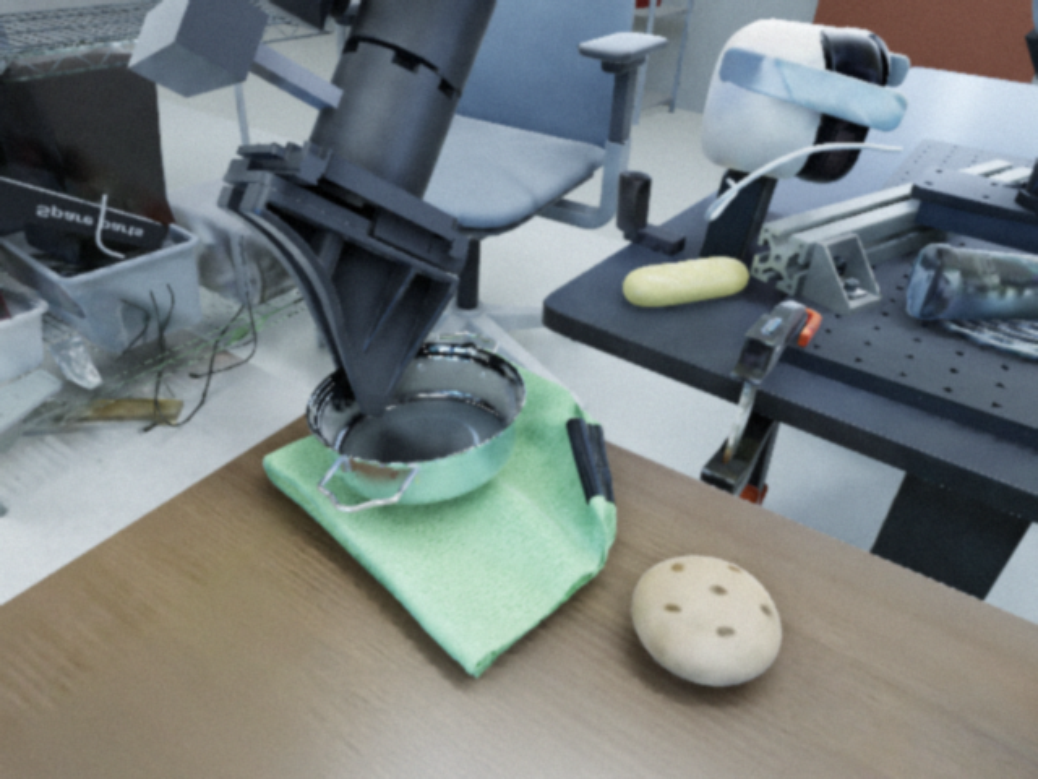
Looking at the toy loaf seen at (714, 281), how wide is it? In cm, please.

2.9 centimetres

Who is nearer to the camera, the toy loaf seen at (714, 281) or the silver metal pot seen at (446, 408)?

the silver metal pot

